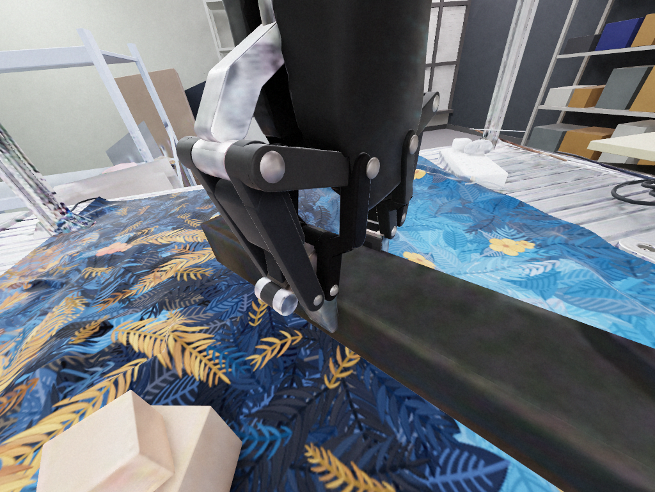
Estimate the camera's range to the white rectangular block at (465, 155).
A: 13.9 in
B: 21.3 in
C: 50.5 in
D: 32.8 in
B
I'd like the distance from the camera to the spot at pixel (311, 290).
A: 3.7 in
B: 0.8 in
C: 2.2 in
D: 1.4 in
A
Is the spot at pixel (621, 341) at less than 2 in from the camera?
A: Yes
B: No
B
